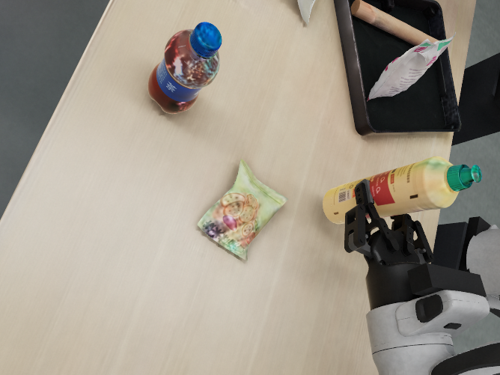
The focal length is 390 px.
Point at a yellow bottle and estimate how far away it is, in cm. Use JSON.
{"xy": [421, 188], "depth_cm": 43.7}
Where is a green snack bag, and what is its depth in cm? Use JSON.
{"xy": [257, 202], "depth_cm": 56.3}
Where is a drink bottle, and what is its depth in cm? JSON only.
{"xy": [175, 74], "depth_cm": 43.0}
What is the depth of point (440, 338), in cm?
40.6
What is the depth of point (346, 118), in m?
0.704
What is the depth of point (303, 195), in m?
0.637
